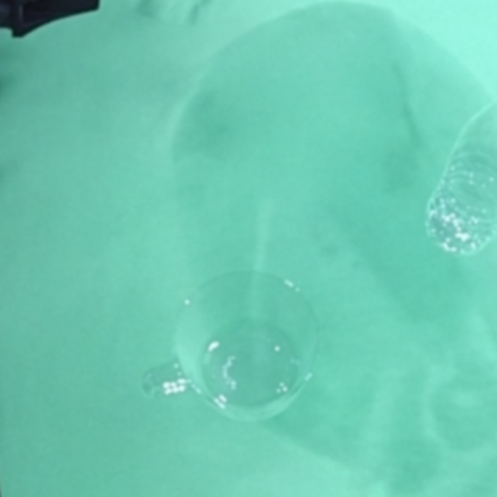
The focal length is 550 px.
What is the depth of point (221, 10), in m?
0.550
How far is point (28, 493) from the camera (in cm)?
36.3
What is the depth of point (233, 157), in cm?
47.2
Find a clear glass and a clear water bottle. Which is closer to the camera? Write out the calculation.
Clear glass: pixel (230, 345), depth ≈ 40.1 cm
Clear water bottle: pixel (476, 193), depth ≈ 35.6 cm
Comparison: 35.6 < 40.1
Closer to the camera: clear water bottle
